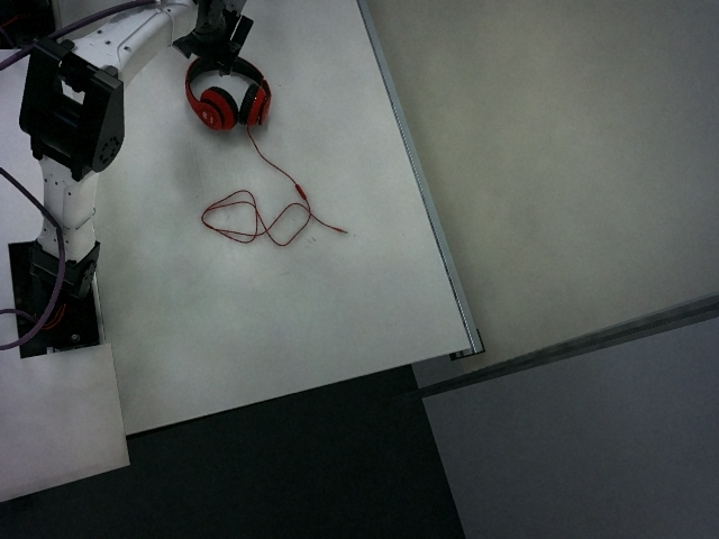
- In the actual world, the spot at (285,212) is how far from the spot at (106,382)?
- Roughly 46.8 cm.
- how far away is the spot at (106,382) from the camera in this shot
- Roughly 86.4 cm.
- Please report the distance between the lens and the spot at (132,352).
- Roughly 90.0 cm.
